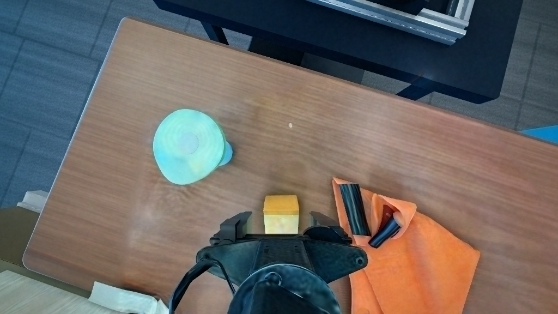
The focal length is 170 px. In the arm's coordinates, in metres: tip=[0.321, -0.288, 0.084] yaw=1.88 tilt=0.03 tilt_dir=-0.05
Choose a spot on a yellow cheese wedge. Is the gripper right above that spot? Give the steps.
Yellow cheese wedge: at (284, 206)
Spot straight below the gripper: (280, 219)
Gap right in the image ≈ 0.003 m
Gap up in the image ≈ 0.014 m
Image right, in the arm's axes = (cos(yaw), sin(yaw)) = (cos(1.88), sin(1.88)) = (-0.304, 0.953)
Image up, in the arm's axes = (-sin(yaw), cos(yaw)) = (-0.953, -0.304)
Move = gap right * image right + gap up * image up = 0.003 * (-0.304, 0.953) + 0.014 * (-0.953, -0.304) = (-0.014, -0.001) m
Target = tip + move = (0.321, -0.288) + (-0.014, -0.001) = (0.307, -0.289) m
Length of the move = sqrt((-0.014)^2 + (-0.001)^2) = 0.014 m
Lined up (within 0.02 m)? 0.014 < 0.02, so yes
